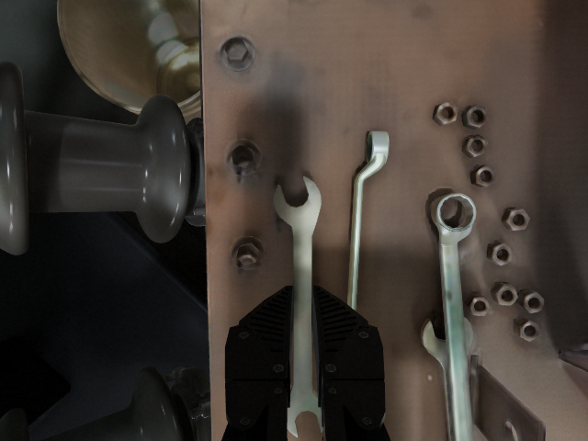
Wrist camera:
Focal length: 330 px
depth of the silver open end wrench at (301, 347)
8.0 inches
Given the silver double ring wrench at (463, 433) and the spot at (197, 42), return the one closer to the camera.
the silver double ring wrench at (463, 433)
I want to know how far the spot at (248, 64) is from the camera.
9.1 inches
